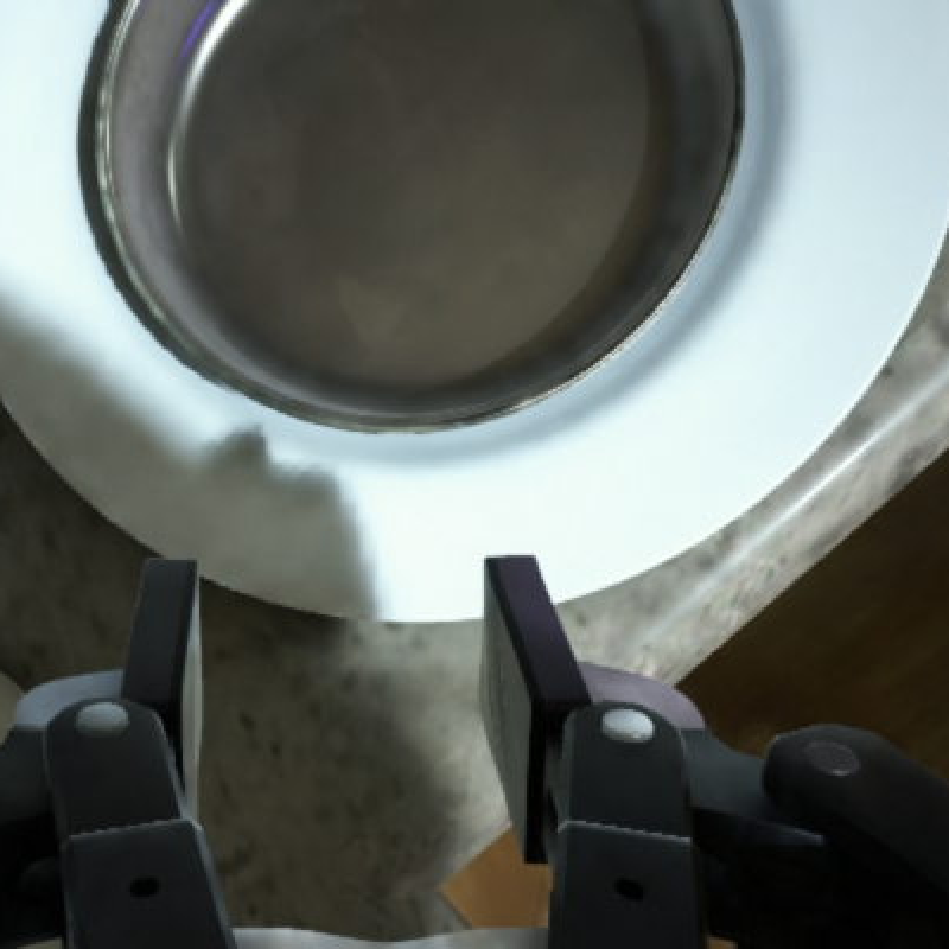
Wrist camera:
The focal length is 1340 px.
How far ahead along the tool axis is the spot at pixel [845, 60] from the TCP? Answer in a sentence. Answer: Only counting the approach direction, the spot at pixel [845, 60] is forward of the fingertip plane by 121 millimeters.
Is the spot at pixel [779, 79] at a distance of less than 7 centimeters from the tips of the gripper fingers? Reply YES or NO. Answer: NO
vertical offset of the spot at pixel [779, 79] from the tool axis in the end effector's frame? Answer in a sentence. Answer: The TCP, moving up or down in gripper coordinates to center on the spot at pixel [779, 79], needs to go 56 millimeters up.
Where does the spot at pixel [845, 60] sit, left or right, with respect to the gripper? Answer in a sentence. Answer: The spot at pixel [845, 60] is positioned to the gripper's right.
